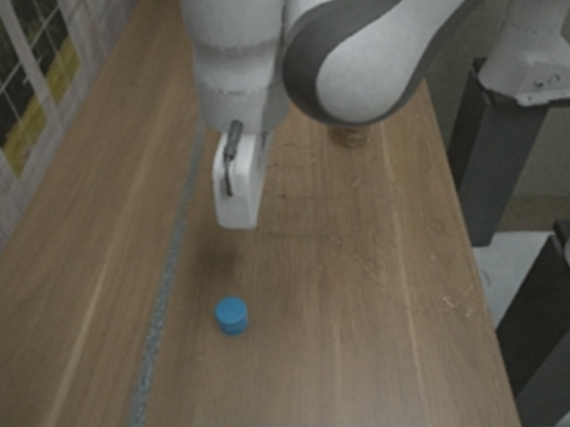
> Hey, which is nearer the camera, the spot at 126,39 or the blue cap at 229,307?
blue cap at 229,307
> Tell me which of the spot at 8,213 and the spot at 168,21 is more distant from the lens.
spot at 168,21
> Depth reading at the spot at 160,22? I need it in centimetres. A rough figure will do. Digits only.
128
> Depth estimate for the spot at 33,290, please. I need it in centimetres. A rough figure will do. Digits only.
73
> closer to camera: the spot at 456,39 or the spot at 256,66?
spot at 256,66
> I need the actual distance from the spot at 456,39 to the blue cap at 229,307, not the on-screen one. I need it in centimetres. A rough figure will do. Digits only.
125
